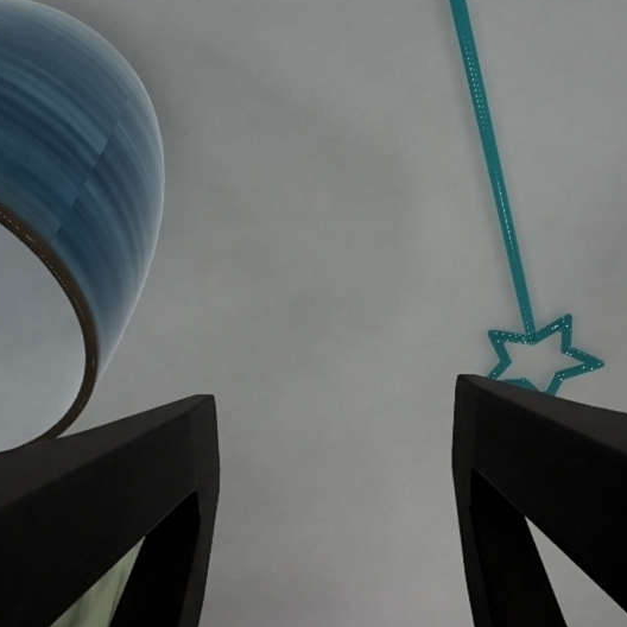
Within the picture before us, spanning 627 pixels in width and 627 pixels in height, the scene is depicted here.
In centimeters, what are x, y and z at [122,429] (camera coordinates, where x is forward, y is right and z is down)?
(7.4, -1.8, 1.1)

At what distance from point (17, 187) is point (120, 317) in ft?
0.117

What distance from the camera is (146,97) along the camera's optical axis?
0.615 feet

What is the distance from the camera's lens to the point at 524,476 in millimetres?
67

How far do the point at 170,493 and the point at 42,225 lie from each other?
64 mm

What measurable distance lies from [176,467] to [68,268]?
0.059m

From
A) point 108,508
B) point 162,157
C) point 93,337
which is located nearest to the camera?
point 108,508

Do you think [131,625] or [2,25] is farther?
[2,25]

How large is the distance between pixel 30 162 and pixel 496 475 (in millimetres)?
95

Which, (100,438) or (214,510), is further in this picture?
(214,510)

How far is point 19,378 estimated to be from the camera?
0.183 metres

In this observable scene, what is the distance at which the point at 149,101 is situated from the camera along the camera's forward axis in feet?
0.620

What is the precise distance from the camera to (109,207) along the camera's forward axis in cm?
14.6

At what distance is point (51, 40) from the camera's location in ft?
0.516

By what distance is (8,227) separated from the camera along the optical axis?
0.122 m

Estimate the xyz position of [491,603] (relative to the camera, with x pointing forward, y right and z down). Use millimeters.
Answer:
(82, 19, 31)

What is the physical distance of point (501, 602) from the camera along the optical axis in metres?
0.082
